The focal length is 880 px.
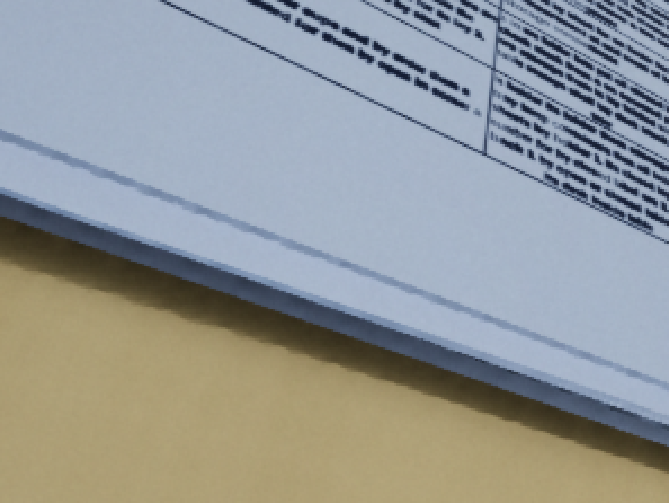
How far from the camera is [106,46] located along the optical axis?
10.9 centimetres

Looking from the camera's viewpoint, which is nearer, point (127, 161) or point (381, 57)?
point (127, 161)

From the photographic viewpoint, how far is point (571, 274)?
12.3 cm

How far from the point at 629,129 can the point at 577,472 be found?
0.060 metres

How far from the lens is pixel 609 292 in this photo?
0.125m

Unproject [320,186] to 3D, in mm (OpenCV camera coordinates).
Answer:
(-1, -8, 112)

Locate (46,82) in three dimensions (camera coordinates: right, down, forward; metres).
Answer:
(-0.031, -0.019, 0.103)

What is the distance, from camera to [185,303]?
0.365ft

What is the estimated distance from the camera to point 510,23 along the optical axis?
0.481 feet

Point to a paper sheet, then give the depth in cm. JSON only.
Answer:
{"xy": [397, 301], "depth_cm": 11.0}

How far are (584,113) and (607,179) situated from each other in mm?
13

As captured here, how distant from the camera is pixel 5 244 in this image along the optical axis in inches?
4.16

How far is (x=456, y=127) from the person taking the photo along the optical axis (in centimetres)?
12.8

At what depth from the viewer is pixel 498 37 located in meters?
0.143
